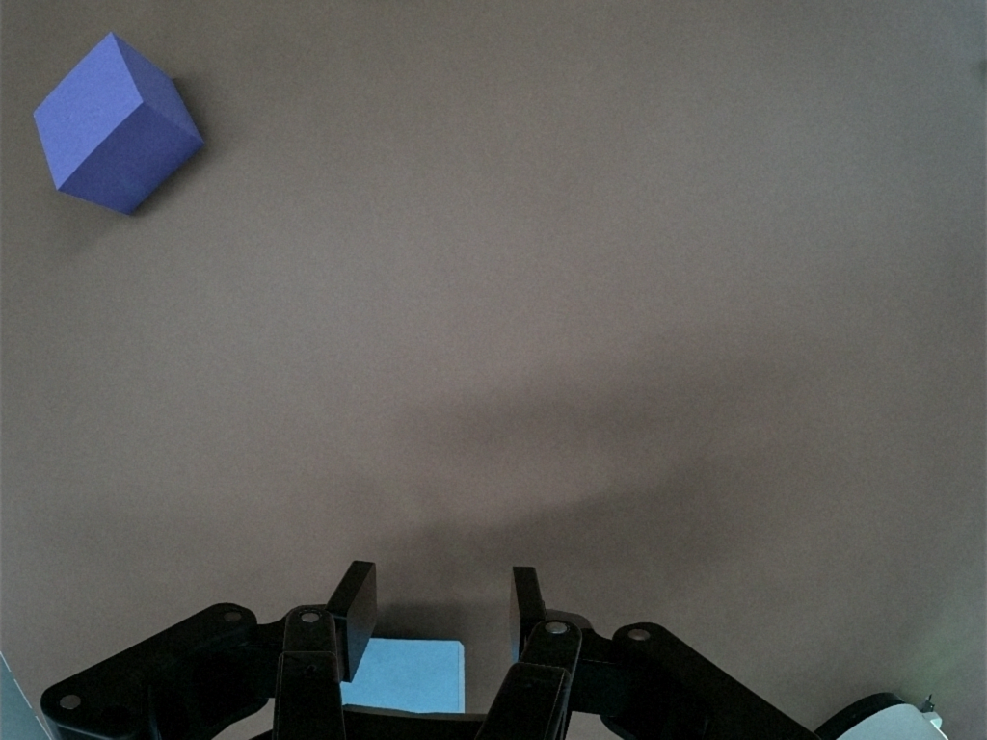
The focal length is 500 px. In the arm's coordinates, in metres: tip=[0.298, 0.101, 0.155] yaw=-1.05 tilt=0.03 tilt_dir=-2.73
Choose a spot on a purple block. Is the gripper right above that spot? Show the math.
Purple block: at (131, 117)
Where the gripper would land: (456, 515)
Offset right in the image ~ -0.148 m
Offset up in the image ~ 0.177 m
Image right, in the arm's axes = (cos(yaw), sin(yaw)) = (cos(-1.05), sin(-1.05)) = (0.498, -0.867)
Image up, in the arm's axes = (-sin(yaw), cos(yaw)) = (0.867, 0.498)
Move = offset right * image right + offset up * image up = -0.148 * (0.498, -0.867) + 0.177 * (0.867, 0.498) = (0.080, 0.216) m
Goal = tip + move = (0.298, 0.101) + (0.080, 0.216) = (0.378, 0.317) m
Length of the move = sqrt(0.080**2 + 0.216**2) = 0.230 m
Lined up (within 0.02 m)? 0.230 >= 0.02, so no
